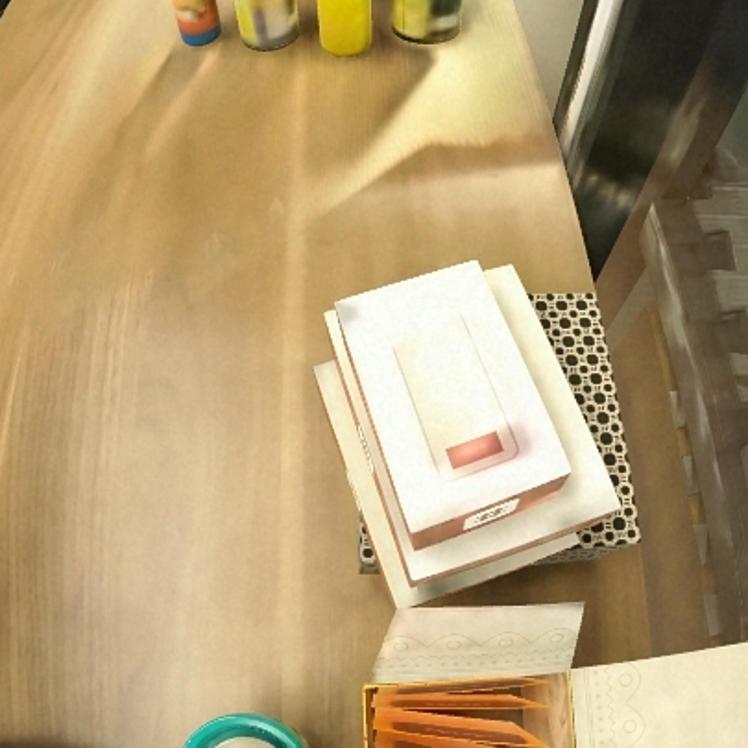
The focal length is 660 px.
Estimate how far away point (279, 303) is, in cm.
35.2
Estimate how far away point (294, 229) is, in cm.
37.4
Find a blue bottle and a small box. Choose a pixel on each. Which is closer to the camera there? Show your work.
Blue bottle: pixel (205, 17), depth ≈ 43.1 cm
Small box: pixel (442, 422), depth ≈ 17.7 cm
Compare the depths: 17.7 < 43.1
Closer to the camera: small box
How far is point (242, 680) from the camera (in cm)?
26.6
